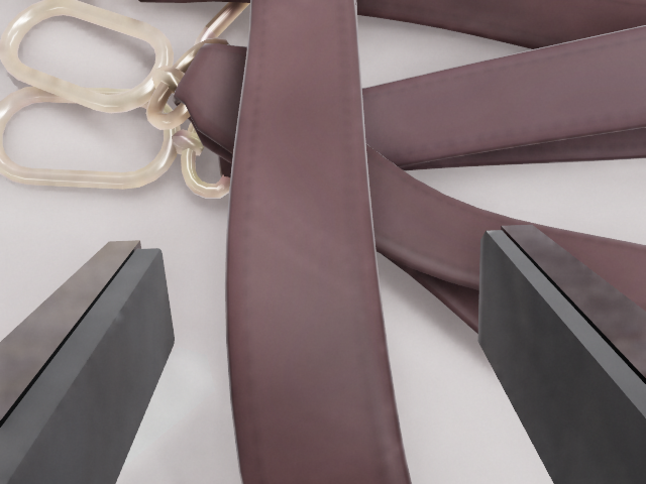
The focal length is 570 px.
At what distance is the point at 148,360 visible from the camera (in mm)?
66

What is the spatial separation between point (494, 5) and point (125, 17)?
0.285 feet

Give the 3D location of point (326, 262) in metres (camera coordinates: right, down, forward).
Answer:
(0.000, 0.003, 0.073)

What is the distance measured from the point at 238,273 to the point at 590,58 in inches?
3.37

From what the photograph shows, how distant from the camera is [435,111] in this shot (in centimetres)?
12.4

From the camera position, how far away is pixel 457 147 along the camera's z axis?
0.400 feet

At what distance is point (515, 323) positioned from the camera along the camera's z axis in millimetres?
63

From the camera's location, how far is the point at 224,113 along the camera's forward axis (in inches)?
4.32

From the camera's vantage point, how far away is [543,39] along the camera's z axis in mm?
140

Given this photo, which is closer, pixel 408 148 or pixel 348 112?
pixel 348 112

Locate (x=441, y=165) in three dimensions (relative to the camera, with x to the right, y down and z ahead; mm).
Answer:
(27, -18, 133)

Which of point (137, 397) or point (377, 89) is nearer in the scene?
point (137, 397)

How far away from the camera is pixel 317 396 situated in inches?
2.64

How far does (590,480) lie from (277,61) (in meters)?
0.08

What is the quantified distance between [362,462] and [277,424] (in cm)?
1.1

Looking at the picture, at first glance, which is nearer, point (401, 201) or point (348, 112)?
point (348, 112)

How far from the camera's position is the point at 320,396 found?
67mm
